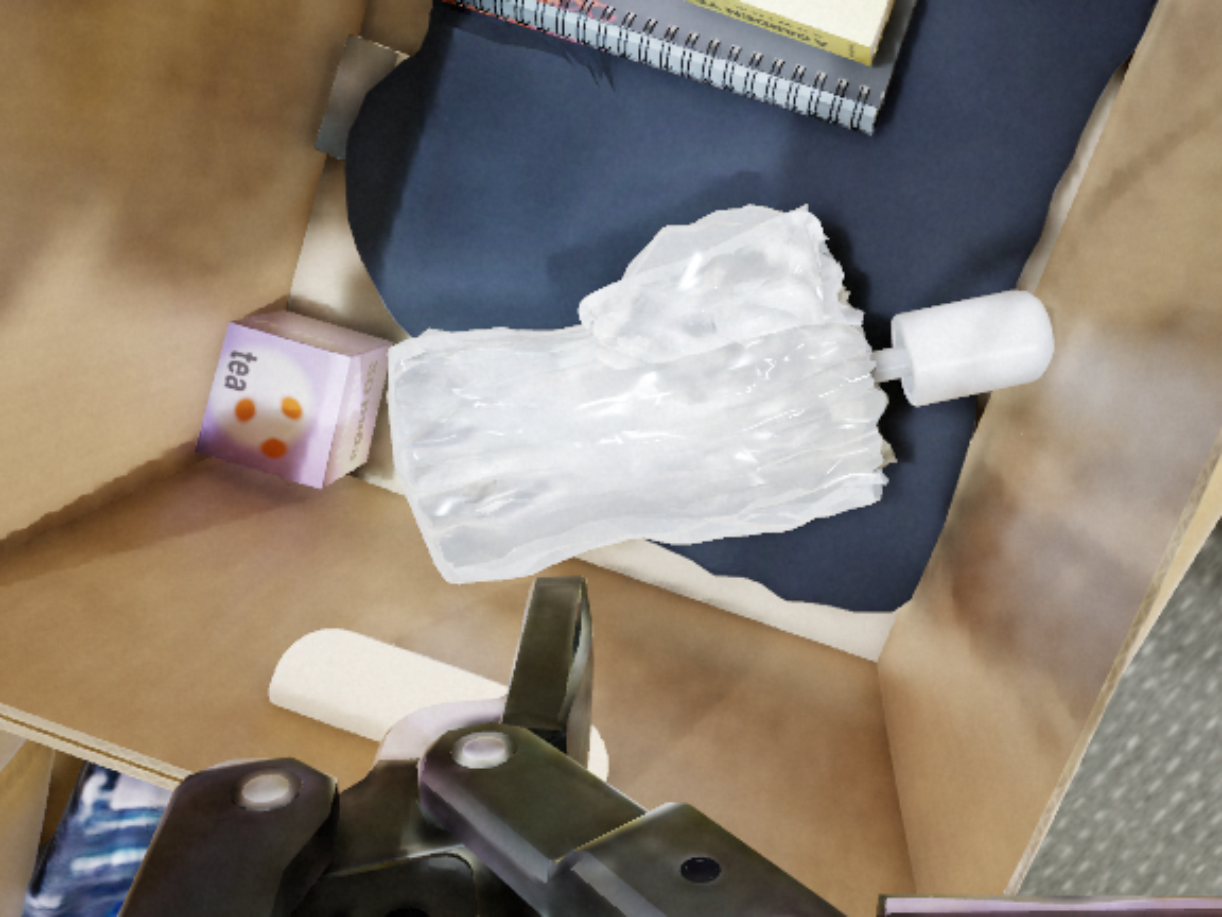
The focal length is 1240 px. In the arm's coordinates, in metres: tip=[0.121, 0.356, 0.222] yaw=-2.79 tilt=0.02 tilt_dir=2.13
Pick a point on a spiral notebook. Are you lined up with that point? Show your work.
Spiral notebook: at (802, 85)
Going straight down, the gripper lands at: (771, 229)
Gap right in the picture ≈ 0.014 m
Gap up in the picture ≈ 0.047 m
Picture right, in the arm's axes = (cos(yaw), sin(yaw)) = (cos(-2.79), sin(-2.79)) = (-0.939, -0.344)
Picture up, in the arm's axes = (-sin(yaw), cos(yaw)) = (0.344, -0.939)
Move = gap right × picture right + gap up × picture up = 0.014 × (-0.939, -0.344) + 0.047 × (0.344, -0.939) = (0.003, -0.049) m
Goal = tip + move = (0.121, 0.356) + (0.003, -0.049) = (0.124, 0.307) m
Length of the move = √(0.003² + (-0.049)²) = 0.049 m
Lined up (within 0.02 m)? 0.049 ≥ 0.02, so no
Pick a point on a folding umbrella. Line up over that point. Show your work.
Folding umbrella: at (516, 436)
Going straight down, the gripper lands at: (771, 229)
Gap right in the picture ≈ -0.091 m
Gap up in the picture ≈ -0.071 m
Picture right, in the arm's axes = (cos(yaw), sin(yaw)) = (cos(-2.79), sin(-2.79)) = (-0.939, -0.344)
Picture up, in the arm's axes = (-sin(yaw), cos(yaw)) = (0.344, -0.939)
Move = gap right × picture right + gap up × picture up = -0.091 × (-0.939, -0.344) + (-0.071) × (0.344, -0.939) = (0.061, 0.098) m
Goal = tip + move = (0.121, 0.356) + (0.061, 0.098) = (0.182, 0.454) m
Length of the move = √(0.061² + 0.098²) = 0.115 m
Lined up already (within 0.02 m)? 0.115 ≥ 0.02, so no
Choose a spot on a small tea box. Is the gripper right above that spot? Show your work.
Small tea box: at (317, 402)
Going straight down, the gripper lands at: (771, 229)
Gap right in the picture ≈ -0.179 m
Gap up in the picture ≈ -0.078 m
Picture right, in the arm's axes = (cos(yaw), sin(yaw)) = (cos(-2.79), sin(-2.79)) = (-0.939, -0.344)
Picture up, in the arm's axes = (-sin(yaw), cos(yaw)) = (0.344, -0.939)
Move = gap right × picture right + gap up × picture up = -0.179 × (-0.939, -0.344) + (-0.078) × (0.344, -0.939) = (0.141, 0.135) m
Goal = tip + move = (0.121, 0.356) + (0.141, 0.135) = (0.262, 0.491) m
Length of the move = √(0.141² + 0.135²) = 0.195 m
Lined up (within 0.02 m)? 0.195 ≥ 0.02, so no
